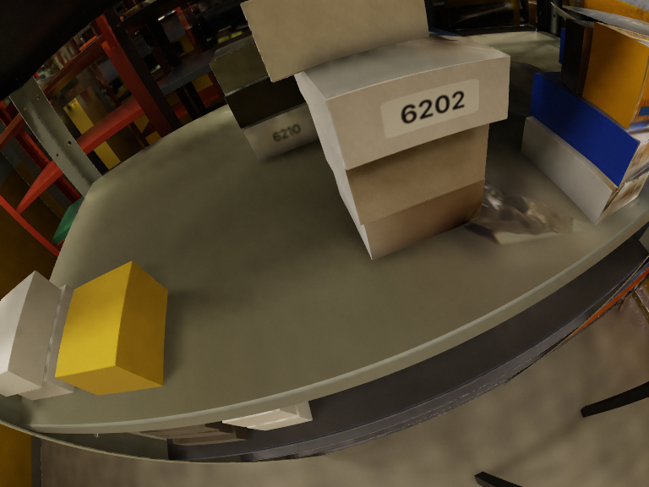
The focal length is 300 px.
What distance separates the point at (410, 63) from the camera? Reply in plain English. The distance between the lens and the point at (410, 63) is 82 mm.
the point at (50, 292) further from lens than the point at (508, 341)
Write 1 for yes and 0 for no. 0
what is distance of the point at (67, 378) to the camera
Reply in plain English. The distance from the camera to the point at (67, 378) comes out to 127 mm.
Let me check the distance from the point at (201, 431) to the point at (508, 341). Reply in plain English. From the point at (201, 431) to the point at (508, 341) it is 434 mm.
